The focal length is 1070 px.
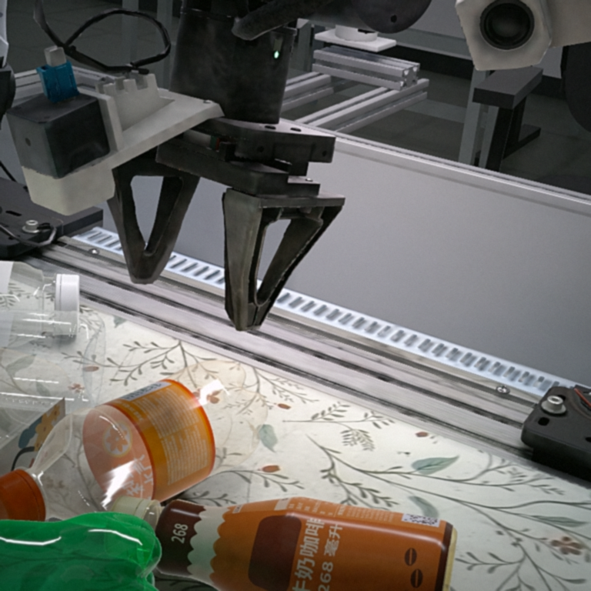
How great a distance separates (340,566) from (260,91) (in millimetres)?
223

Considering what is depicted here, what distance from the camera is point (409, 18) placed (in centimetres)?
46.2

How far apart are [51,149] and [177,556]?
0.19 metres

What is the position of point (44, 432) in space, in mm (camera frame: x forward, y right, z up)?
(561, -132, -72)

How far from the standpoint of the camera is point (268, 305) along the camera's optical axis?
535mm

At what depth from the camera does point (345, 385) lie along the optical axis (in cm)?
71.4

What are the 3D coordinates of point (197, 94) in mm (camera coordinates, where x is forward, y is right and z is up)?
(509, -47, 96)

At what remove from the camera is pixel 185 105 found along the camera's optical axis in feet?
1.64

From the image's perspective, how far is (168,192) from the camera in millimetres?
593

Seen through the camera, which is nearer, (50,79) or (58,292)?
(50,79)

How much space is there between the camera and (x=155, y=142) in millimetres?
482

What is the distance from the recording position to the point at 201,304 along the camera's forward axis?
801mm

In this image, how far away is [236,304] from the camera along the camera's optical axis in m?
0.52

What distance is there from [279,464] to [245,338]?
0.16 meters

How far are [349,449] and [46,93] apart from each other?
0.29 metres

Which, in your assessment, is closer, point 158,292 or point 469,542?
point 469,542

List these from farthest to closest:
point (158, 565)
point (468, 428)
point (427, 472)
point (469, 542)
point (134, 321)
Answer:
point (134, 321), point (468, 428), point (427, 472), point (469, 542), point (158, 565)
